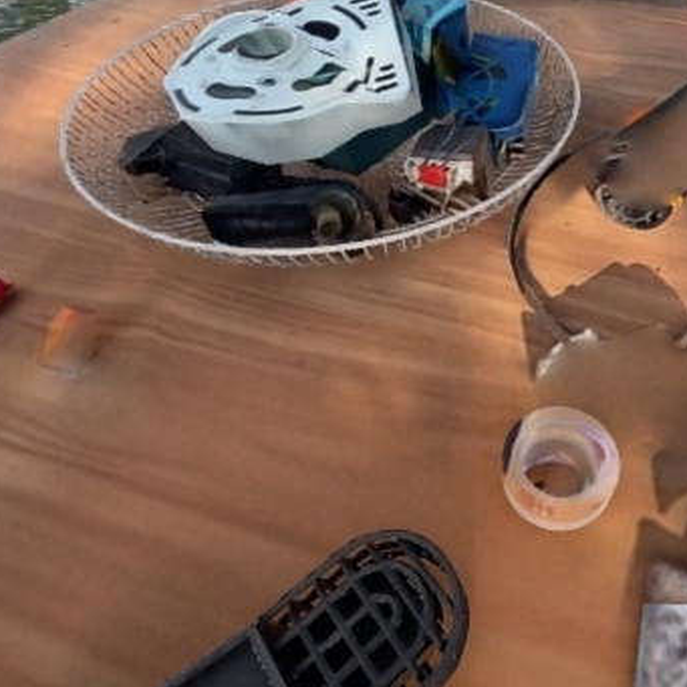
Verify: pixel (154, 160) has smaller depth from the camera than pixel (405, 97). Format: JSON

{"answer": false}

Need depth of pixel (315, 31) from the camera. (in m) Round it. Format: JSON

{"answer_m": 0.31}

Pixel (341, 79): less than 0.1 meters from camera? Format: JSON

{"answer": false}

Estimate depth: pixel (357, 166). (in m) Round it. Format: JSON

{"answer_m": 0.35}

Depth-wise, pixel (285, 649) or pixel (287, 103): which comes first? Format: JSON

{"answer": "pixel (285, 649)"}

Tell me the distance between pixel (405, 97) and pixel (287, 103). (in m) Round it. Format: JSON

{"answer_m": 0.06}

